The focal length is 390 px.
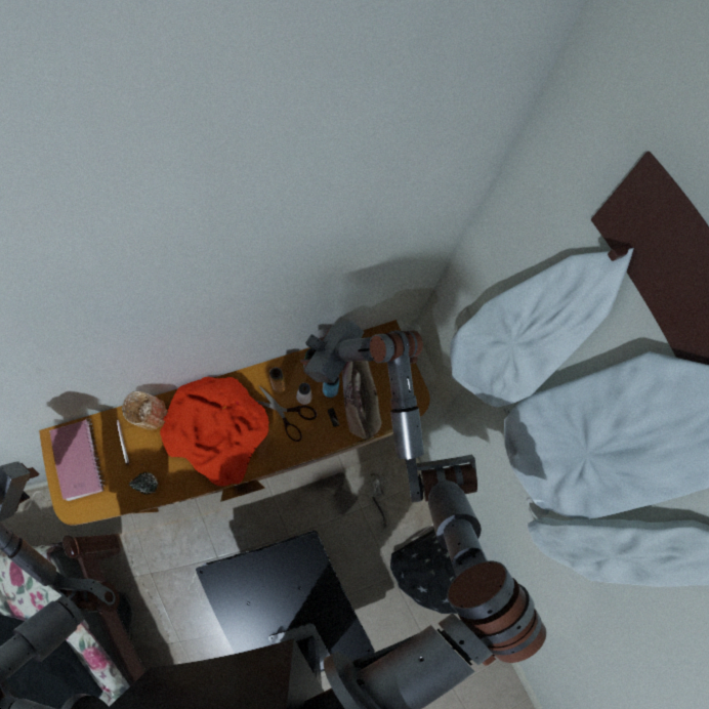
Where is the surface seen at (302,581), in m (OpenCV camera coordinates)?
(-0.193, 0.803, 1.200)

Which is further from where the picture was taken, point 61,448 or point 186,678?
point 61,448

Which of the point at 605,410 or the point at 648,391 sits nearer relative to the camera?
the point at 648,391

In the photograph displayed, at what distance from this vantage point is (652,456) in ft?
1.457

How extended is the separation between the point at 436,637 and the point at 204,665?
1.300ft

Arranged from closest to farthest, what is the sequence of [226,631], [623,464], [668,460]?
[668,460] → [623,464] → [226,631]

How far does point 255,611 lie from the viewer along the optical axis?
1.138 metres

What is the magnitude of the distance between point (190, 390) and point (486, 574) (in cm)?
83.1

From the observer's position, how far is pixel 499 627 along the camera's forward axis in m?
0.376

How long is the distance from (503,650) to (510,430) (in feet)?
1.699

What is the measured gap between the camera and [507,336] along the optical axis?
69.7 cm

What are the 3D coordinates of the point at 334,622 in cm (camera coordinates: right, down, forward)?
(-9.0, 95.8, 115.3)

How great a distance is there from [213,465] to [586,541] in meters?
0.864

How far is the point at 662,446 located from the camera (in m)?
0.426

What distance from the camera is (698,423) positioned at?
0.363 meters

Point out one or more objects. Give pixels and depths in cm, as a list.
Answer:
- pink spiral notebook [74, 476]: 86.3 cm
- speckled beige container [149, 408]: 98.2 cm
- orange fabric garment [224, 412]: 95.3 cm

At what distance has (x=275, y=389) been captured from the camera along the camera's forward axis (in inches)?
40.40

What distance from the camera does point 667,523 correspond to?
454 millimetres
